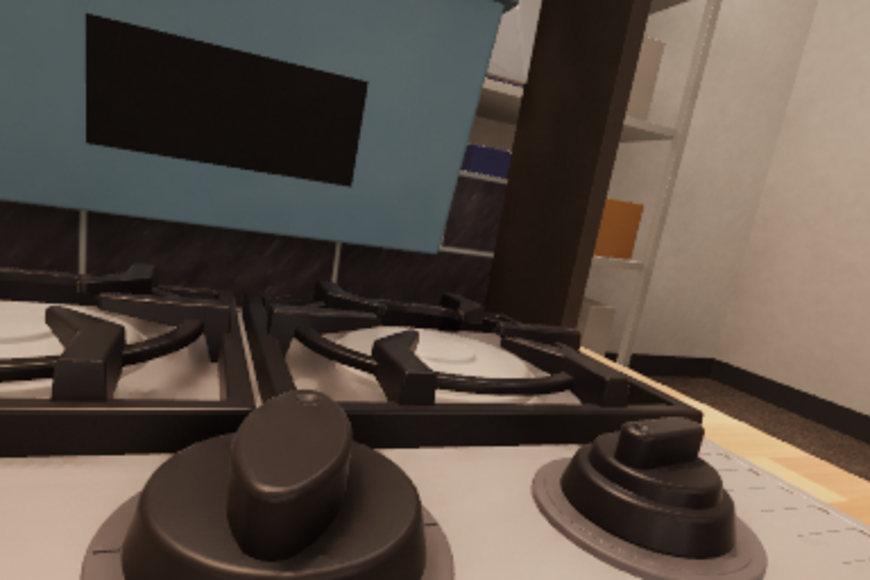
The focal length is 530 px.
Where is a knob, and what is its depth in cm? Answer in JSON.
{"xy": [694, 519], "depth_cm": 10.3}
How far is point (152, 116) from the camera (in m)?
0.225
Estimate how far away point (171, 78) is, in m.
0.222
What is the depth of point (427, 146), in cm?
26.8
